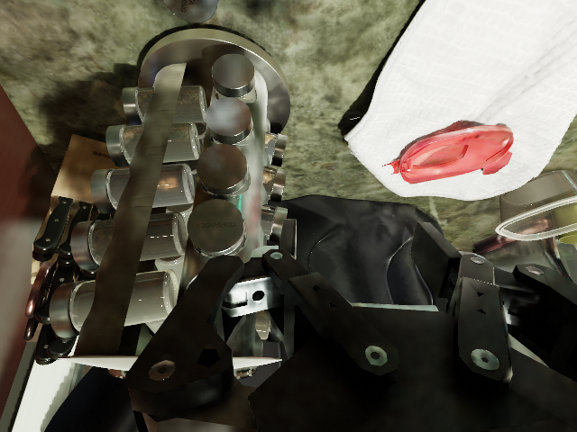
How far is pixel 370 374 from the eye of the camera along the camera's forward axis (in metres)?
0.065

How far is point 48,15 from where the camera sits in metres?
0.321

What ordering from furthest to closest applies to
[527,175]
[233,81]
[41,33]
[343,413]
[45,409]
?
[527,175] > [45,409] > [41,33] > [233,81] > [343,413]

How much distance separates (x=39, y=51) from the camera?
35.7 centimetres

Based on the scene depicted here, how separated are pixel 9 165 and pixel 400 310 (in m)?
0.561

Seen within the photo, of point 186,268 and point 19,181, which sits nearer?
point 186,268

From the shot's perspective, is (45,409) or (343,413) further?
(45,409)

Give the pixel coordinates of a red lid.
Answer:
(480, 152)

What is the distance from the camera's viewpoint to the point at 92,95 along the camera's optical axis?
1.361 feet

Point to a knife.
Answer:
(64, 207)

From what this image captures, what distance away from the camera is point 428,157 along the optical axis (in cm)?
52.4

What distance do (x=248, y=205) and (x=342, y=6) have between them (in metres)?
0.236

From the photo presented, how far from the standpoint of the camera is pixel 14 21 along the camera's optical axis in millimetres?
325

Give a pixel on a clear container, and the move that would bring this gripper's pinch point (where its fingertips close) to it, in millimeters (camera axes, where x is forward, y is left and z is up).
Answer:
(575, 198), offset (371, -486, 42)

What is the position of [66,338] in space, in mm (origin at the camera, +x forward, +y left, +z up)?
(363, 266, -148)

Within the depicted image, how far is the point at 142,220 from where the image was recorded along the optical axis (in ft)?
0.833

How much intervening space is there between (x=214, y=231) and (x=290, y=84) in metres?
0.263

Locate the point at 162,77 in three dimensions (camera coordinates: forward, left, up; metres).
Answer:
(0.338, 0.141, 0.155)

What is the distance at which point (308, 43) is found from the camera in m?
0.354

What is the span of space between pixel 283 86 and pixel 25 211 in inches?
18.18
